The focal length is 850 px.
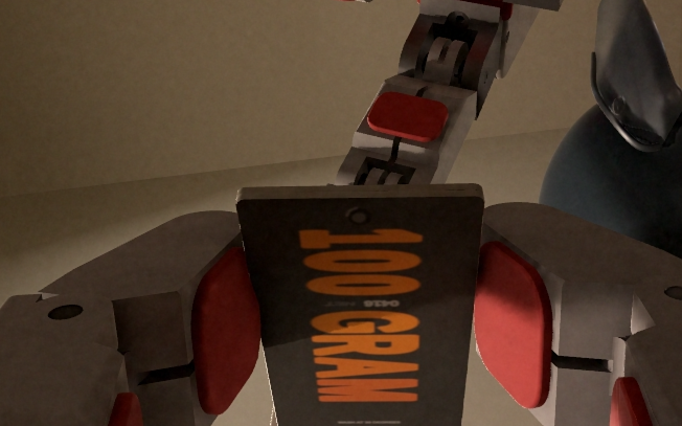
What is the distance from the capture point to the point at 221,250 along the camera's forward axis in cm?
17.7

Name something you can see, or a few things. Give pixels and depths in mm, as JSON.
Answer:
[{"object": "dark grey card", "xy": [359, 273], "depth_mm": 185}]

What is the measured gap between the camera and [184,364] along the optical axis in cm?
16.4

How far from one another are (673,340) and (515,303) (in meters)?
0.044

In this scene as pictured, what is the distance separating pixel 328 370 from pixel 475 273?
5.0cm

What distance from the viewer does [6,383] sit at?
4.99 inches

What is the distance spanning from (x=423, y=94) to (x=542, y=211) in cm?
16.9

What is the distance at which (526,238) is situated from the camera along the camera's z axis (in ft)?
0.582

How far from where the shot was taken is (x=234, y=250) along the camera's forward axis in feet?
0.594

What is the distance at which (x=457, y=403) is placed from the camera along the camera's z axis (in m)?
0.221

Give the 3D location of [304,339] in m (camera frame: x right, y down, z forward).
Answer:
(-0.009, 0.030, 0.203)

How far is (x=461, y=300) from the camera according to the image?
191 mm

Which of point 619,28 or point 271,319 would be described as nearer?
point 271,319

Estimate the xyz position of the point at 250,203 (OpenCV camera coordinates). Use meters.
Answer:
(-0.018, -0.002, 0.171)

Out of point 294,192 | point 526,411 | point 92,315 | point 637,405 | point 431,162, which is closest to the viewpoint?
point 637,405

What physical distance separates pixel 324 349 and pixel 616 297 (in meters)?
0.076

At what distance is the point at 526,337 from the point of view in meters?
0.168

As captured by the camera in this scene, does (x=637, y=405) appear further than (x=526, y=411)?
No
